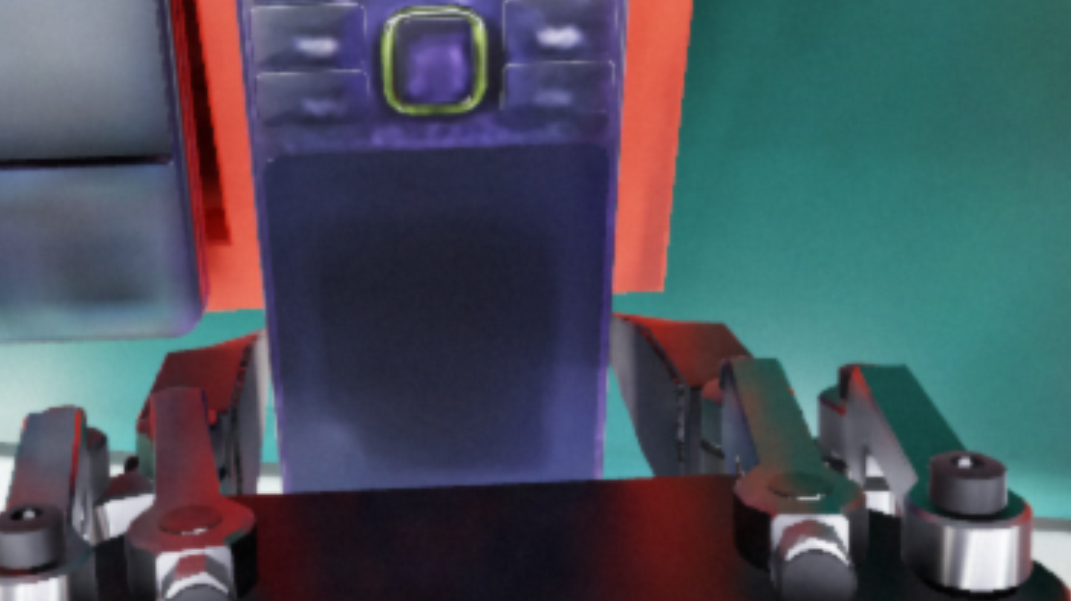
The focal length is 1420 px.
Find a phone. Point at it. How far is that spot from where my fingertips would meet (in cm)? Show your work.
Where the fingertips would meet: pixel (436, 335), depth ≈ 23.2 cm
Phone: pixel (454, 119), depth ≈ 20.1 cm
Ahead = object depth − fingertip depth = 20.1 − 23.2 = -3.1 cm
Right of the fingertips ≈ 0.2 cm
Down from the fingertips ≈ -3.5 cm
Distance = √(ahead² + right² + down²) = √((-3.1)² + 0.2² + (-3.5)²) = 4.7 cm
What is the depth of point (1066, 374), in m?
0.359
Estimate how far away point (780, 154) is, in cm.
31.6
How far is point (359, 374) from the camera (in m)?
0.222
